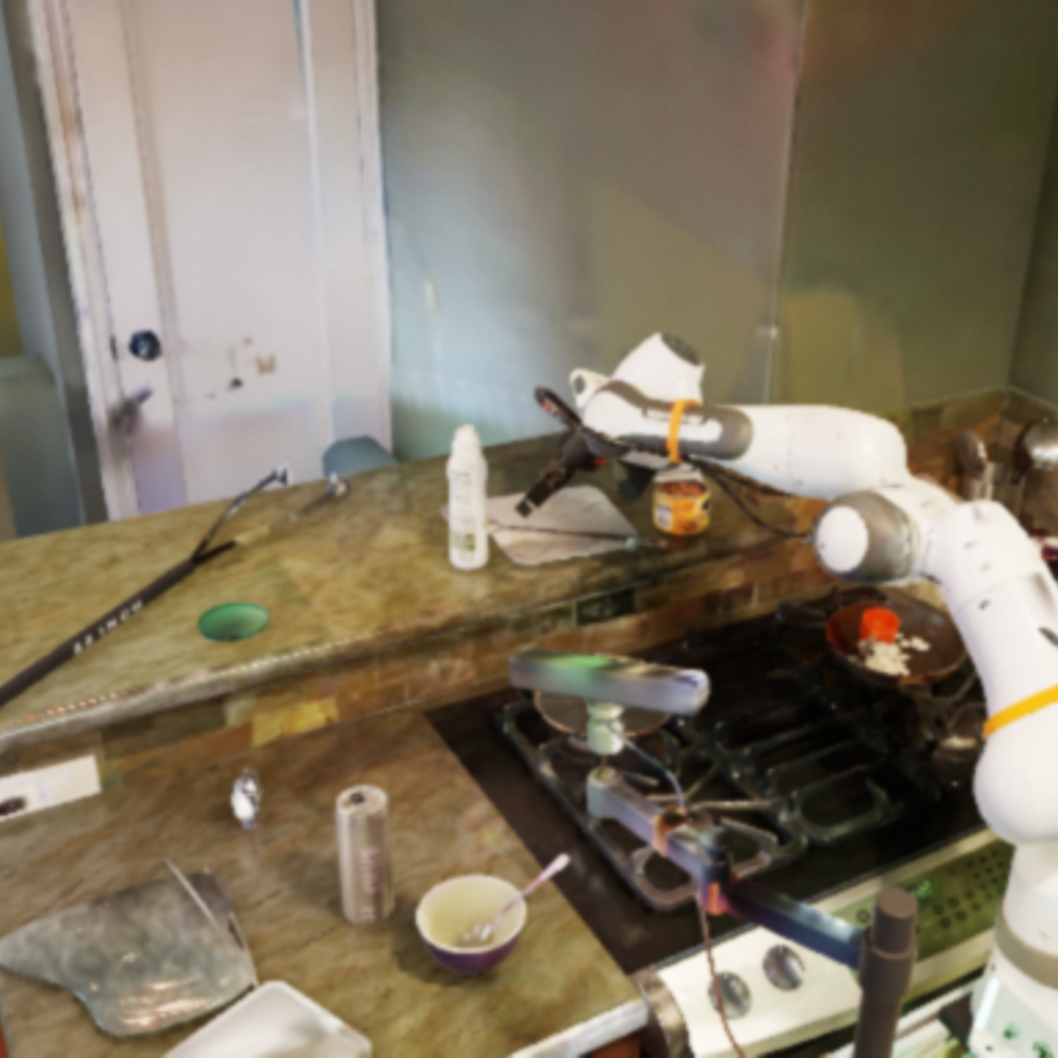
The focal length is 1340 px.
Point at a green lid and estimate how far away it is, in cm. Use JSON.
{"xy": [238, 621], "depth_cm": 171.3}
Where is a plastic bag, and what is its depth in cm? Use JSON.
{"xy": [144, 949], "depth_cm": 141.0}
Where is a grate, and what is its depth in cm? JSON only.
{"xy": [907, 761], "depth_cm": 173.9}
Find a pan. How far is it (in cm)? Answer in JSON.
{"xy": [949, 640], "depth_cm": 193.9}
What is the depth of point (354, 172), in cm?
314.7
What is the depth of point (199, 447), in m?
3.222
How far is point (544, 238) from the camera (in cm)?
253.4
